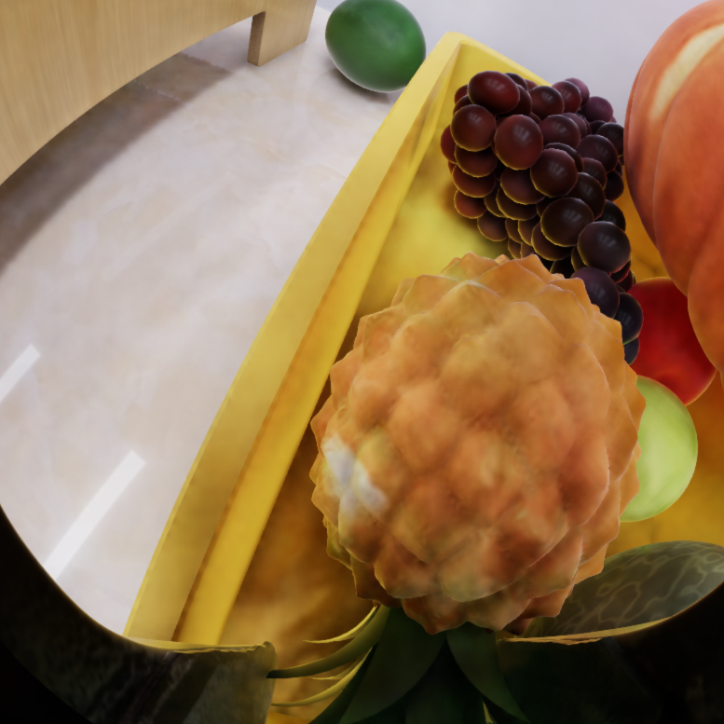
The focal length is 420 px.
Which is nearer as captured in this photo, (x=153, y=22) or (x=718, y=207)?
(x=718, y=207)

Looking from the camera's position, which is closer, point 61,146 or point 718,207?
point 718,207

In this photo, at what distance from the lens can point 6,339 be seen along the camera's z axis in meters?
0.132

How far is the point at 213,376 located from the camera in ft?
0.509

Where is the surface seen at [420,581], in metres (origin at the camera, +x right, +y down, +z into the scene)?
(0.012, 0.046, 0.078)

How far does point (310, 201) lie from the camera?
0.196m

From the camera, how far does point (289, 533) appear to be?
141mm

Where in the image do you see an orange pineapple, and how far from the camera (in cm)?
(509, 457), 7.4 cm

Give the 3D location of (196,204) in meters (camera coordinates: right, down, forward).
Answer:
(-0.079, -0.075, 0.178)

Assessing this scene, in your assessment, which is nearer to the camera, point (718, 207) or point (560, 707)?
point (560, 707)

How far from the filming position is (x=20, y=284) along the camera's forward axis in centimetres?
14.0

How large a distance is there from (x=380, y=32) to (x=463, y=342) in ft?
0.708

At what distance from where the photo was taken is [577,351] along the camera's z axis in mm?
81

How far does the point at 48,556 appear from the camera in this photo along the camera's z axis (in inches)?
4.43

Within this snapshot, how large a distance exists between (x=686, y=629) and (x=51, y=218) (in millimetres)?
248

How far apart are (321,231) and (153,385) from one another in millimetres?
90

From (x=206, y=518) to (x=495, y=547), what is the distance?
60 mm

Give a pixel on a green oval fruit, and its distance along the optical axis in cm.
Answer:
(385, 36), 19.0 cm

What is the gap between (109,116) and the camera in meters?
0.181
